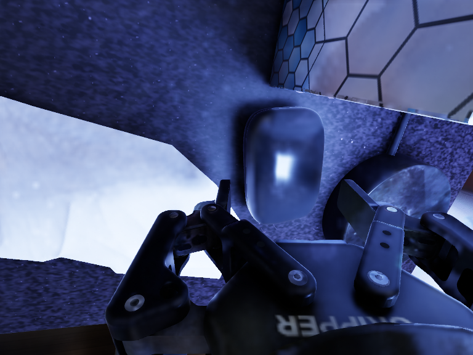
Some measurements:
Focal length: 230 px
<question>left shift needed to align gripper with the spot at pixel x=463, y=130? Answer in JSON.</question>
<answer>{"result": false}</answer>
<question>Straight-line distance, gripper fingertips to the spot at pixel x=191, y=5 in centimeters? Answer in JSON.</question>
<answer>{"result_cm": 12.9}</answer>
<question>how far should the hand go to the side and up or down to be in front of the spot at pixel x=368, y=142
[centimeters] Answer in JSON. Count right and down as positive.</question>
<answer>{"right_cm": 8.5, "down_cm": -1.9}</answer>
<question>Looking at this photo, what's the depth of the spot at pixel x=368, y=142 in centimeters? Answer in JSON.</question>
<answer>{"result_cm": 21.0}</answer>
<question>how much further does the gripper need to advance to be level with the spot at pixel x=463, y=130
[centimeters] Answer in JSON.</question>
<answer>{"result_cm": 8.2}</answer>
